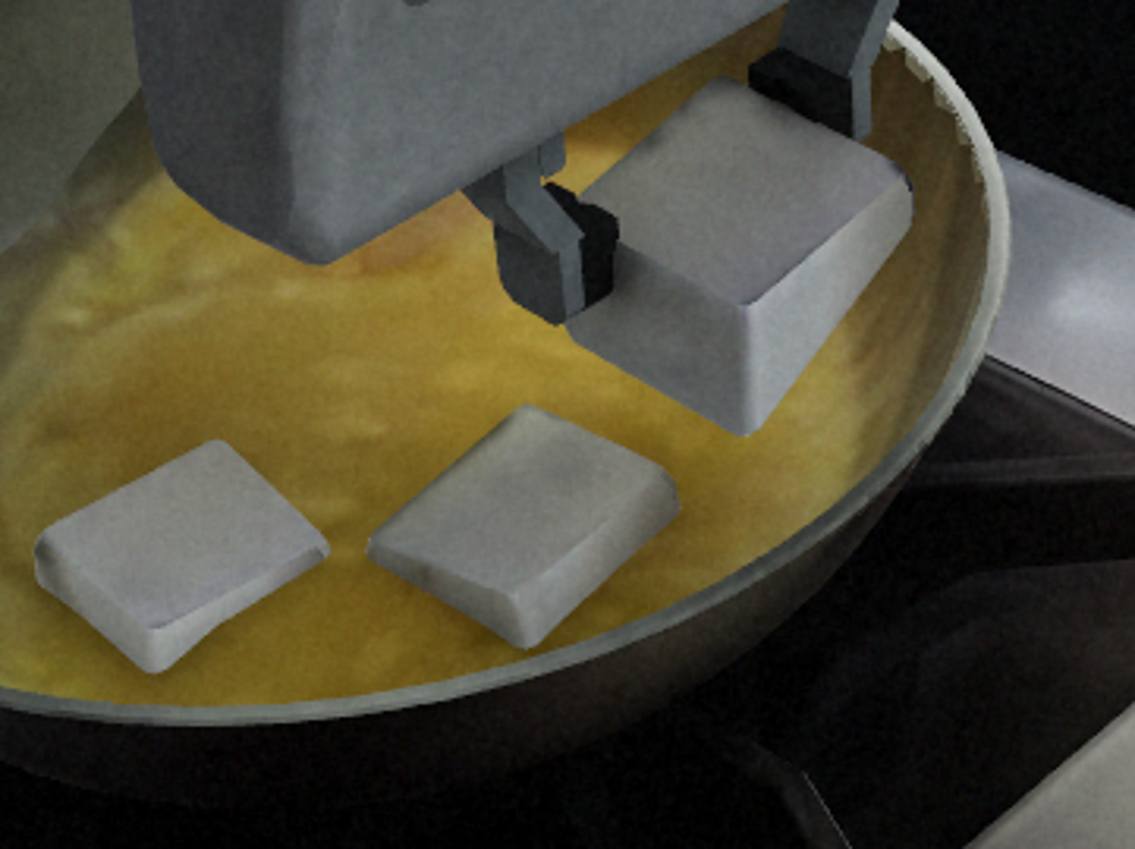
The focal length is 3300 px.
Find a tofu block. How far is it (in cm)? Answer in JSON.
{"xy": [734, 243], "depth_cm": 57.8}
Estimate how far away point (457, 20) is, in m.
0.52
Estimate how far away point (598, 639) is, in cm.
57.4
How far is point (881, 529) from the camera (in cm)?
71.4
